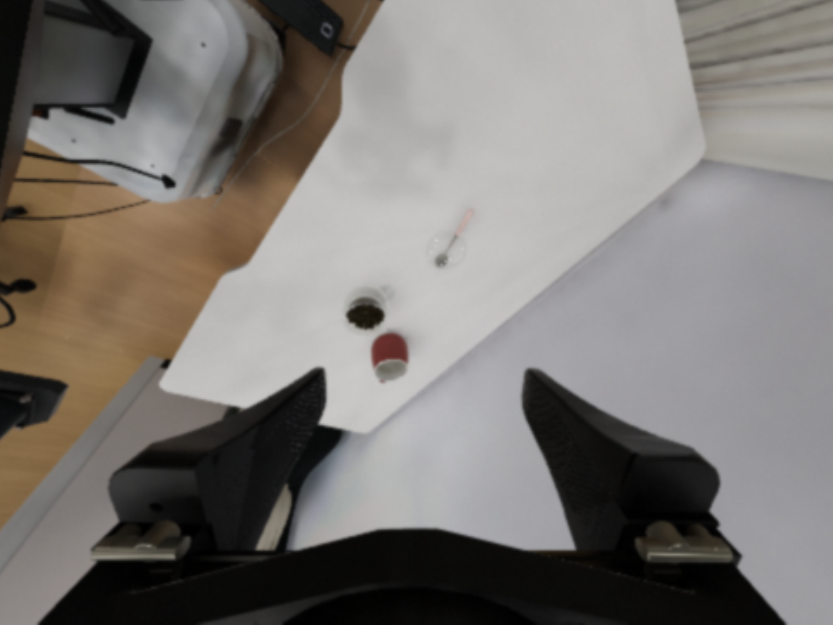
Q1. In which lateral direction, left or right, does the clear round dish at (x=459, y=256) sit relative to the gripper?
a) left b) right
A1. b)

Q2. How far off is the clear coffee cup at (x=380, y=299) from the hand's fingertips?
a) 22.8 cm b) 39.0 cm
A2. b)

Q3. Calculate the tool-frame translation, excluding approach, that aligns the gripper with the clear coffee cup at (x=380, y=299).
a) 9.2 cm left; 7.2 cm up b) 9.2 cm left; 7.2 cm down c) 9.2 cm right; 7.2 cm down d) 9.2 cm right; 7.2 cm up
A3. b)

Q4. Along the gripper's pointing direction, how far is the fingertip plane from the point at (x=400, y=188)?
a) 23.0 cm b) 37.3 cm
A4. b)

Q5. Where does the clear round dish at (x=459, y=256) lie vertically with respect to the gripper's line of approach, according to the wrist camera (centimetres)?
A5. 0.5 cm up.

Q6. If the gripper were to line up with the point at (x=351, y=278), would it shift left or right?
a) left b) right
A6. a)

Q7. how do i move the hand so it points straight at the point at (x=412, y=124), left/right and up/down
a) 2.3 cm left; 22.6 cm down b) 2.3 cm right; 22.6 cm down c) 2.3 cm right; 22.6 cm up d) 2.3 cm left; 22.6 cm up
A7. d)

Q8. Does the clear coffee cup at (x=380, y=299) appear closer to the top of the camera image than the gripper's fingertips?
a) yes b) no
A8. a)

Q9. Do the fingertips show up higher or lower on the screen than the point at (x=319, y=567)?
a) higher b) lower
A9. a)

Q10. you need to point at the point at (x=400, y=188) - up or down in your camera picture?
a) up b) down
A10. a)

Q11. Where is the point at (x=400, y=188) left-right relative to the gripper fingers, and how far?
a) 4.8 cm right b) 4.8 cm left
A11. b)

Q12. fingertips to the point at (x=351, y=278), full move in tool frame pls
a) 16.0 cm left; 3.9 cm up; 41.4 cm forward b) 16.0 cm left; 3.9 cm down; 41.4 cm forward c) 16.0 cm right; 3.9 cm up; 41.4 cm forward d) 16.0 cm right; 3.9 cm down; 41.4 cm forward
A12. b)

